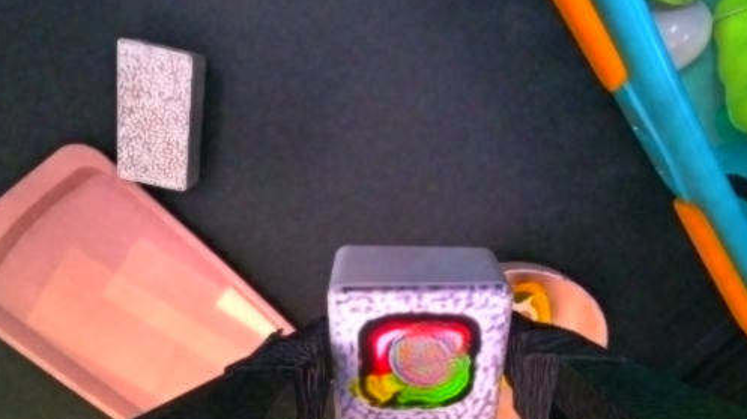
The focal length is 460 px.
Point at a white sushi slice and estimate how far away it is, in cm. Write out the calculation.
Location: (396, 349)
Edge pixels: (329, 337), (507, 337)
Apparent span = 507 - 329 = 178 px
True span ≈ 3.7 cm
Depth = focal length · true span / apparent span = 460 · 3.7 / 178 = 9.6 cm
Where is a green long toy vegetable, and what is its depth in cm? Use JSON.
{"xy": [744, 86], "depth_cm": 21.5}
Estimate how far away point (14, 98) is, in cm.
25.0
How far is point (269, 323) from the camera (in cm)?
30.9
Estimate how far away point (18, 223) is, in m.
0.270
